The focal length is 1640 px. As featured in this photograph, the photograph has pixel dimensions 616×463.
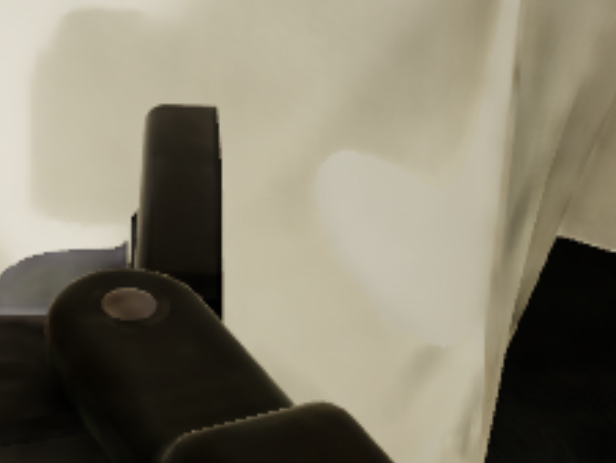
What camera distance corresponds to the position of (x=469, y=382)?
1.006ft

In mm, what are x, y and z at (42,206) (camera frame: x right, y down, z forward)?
(-50, -5, 308)

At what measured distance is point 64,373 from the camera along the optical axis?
117mm

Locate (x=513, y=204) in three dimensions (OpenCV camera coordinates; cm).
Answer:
(3.6, -0.5, 29.1)

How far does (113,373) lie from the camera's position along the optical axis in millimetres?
112

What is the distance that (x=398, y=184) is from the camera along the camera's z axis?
286 mm

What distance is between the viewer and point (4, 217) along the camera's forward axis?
31.2 cm

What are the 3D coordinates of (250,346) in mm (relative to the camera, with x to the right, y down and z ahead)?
(-11, 21, 308)

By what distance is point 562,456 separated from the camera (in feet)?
1.316

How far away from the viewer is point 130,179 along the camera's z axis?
0.979 ft

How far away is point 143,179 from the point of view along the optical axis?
146 millimetres

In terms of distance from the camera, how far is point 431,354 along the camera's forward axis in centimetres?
30.6
